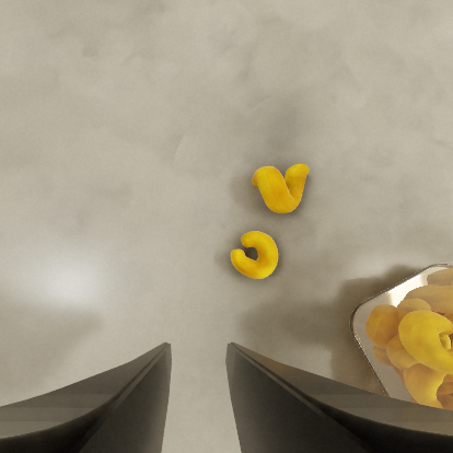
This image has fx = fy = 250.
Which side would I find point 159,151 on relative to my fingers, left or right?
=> left
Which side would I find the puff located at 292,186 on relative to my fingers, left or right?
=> right
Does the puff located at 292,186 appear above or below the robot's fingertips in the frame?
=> above
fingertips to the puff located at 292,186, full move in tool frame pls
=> 6.9 cm to the right, then 3.7 cm up, then 10.9 cm forward
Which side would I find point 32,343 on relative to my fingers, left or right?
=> left
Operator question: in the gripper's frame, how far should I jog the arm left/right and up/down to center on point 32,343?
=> 11.5 cm to the left, then 5.9 cm down
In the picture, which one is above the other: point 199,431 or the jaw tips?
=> the jaw tips
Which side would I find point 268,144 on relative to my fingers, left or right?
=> right
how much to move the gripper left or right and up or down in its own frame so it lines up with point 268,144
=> 5.7 cm to the right, then 6.1 cm up
